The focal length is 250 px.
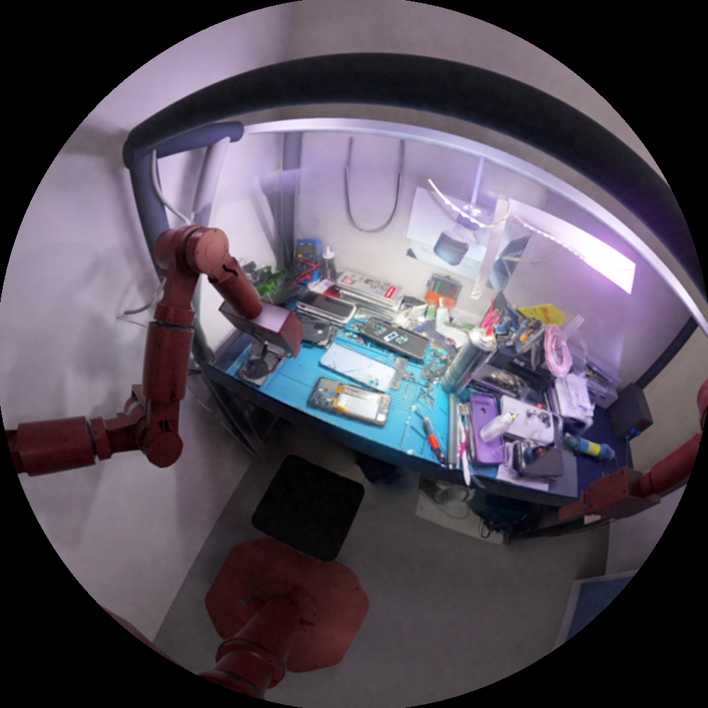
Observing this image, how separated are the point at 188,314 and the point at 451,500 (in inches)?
47.84

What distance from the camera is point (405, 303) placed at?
719 mm

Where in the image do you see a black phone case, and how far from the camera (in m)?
[411,350], 0.599 m

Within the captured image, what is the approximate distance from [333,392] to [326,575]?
742 mm

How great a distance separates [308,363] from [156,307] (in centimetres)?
36.3

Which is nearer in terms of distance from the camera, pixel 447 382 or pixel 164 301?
pixel 164 301

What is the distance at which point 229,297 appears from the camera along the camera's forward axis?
0.298m

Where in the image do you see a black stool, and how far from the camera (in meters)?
(315, 502), 0.684 meters

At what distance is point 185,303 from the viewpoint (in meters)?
0.261

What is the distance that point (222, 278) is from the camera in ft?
0.884

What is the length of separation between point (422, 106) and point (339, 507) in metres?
0.882

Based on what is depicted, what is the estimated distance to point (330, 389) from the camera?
0.505 meters

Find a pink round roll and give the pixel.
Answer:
[560,350]

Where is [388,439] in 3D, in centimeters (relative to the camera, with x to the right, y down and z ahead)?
(6.7, 16.5, 45.3)

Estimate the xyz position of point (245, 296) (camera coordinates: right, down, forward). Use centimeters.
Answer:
(-15.0, -8.0, 31.2)

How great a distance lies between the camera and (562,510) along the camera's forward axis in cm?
24.1

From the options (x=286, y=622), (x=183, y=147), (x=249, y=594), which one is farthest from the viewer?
(x=249, y=594)

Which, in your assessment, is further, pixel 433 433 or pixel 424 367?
pixel 424 367

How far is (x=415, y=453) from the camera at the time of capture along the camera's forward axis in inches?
17.18

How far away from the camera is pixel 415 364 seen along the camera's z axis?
58.2 centimetres
